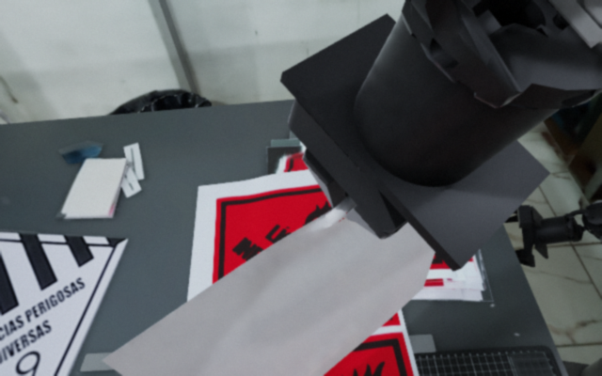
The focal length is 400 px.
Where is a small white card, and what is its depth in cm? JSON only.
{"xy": [131, 184], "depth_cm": 83.7}
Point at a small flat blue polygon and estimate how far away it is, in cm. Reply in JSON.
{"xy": [72, 152], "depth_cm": 92.0}
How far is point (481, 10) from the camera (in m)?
0.10
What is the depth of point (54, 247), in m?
0.75
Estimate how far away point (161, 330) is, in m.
0.23
